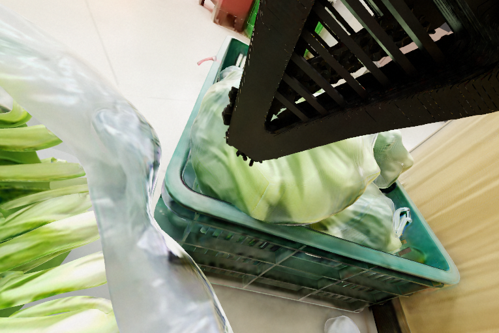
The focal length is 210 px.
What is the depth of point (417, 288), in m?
0.288
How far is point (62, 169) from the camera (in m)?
0.217
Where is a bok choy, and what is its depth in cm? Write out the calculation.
Pixel: (32, 244)
Edges: (0, 243), (9, 270)
Apparent size = sqrt((9 - 0)^2 + (270 - 243)^2) = 28 px
Actual size: about 2.4 cm
Depth = focal length * actual size / apparent size = 210 * 2.4 / 28 = 18.0 cm
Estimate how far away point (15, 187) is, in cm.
20.7
